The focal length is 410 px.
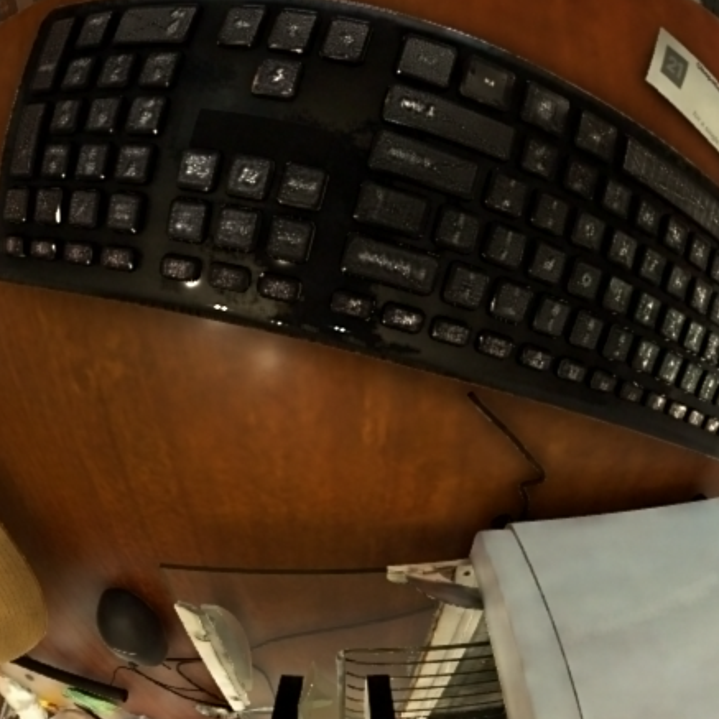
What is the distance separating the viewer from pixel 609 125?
12.7 centimetres

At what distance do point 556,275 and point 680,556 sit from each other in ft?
0.528

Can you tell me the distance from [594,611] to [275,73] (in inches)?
9.48

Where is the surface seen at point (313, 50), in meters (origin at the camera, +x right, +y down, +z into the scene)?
(-0.015, -0.112, 0.120)

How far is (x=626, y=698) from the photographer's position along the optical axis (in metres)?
0.092

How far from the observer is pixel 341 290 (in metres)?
0.144

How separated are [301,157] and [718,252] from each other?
0.193m

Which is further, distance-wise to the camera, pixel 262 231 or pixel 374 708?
pixel 262 231

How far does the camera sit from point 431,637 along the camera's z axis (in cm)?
22.8

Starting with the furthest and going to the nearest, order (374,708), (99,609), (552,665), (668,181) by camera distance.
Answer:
1. (99,609)
2. (668,181)
3. (552,665)
4. (374,708)

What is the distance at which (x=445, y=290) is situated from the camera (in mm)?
145

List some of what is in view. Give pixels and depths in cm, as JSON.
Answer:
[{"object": "black keyboard", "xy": [234, 166], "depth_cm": 12.8}, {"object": "black computer mouse", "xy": [120, 629], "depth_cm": 23.1}]

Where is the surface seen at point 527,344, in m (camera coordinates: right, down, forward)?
(0.066, -0.007, 0.154)

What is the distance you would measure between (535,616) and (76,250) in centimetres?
23.4

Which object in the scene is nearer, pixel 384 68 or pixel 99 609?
pixel 384 68

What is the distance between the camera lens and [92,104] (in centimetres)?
11.5

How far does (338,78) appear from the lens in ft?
0.406

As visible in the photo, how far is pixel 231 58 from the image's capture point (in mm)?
119
